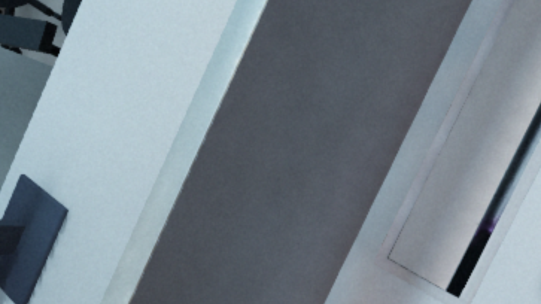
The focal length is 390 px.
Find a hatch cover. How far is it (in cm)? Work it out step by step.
Pixel: (514, 102)
Edge pixels: (460, 112), (521, 142)
Span in the image = sqrt((521 - 460)**2 + (142 - 112)**2) = 68 px
Real span ~ 7.5 cm
Depth = focal length * real span / span in the image = 390 * 7.5 / 68 = 43.0 cm
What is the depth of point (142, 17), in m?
0.711
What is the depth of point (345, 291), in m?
0.495
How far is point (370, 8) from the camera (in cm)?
26.0
